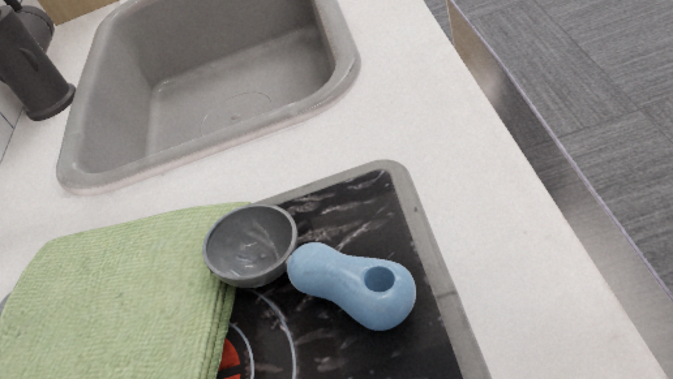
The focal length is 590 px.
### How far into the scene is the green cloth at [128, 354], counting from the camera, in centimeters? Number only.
21.4

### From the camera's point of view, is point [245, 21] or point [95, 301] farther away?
point [245, 21]

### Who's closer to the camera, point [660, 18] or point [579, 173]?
point [579, 173]

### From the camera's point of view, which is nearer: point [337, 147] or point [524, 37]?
point [337, 147]

